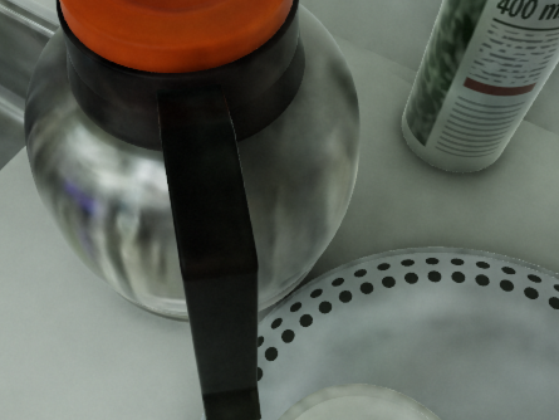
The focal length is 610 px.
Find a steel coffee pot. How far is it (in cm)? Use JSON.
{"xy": [158, 176], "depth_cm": 23.7}
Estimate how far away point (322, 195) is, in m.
0.261
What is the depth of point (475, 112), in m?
0.340
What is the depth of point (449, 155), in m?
0.376
